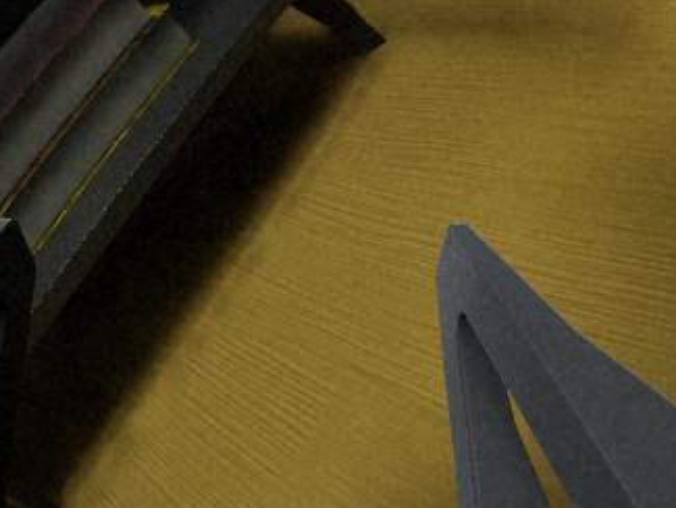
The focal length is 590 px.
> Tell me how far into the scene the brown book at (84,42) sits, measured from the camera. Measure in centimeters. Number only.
34.7
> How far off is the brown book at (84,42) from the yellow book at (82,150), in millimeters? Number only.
74
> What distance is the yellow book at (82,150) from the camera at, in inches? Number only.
14.7
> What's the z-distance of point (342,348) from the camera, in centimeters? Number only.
37.0
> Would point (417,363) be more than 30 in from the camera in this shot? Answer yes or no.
no
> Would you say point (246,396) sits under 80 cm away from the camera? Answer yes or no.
yes
